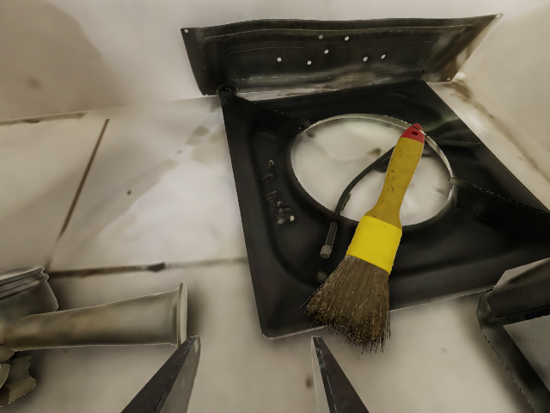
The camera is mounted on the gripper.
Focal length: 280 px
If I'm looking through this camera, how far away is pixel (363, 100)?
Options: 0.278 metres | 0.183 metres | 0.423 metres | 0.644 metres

0.278 metres

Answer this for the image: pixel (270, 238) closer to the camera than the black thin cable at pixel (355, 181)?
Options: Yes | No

Yes

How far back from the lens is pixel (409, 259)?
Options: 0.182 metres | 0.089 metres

0.182 metres

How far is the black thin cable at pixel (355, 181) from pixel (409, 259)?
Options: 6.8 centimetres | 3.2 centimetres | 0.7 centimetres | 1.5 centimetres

6.8 centimetres

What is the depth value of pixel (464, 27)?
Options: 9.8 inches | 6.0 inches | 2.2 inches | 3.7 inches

9.8 inches

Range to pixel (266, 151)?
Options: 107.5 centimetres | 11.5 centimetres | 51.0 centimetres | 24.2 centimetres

24.2 centimetres

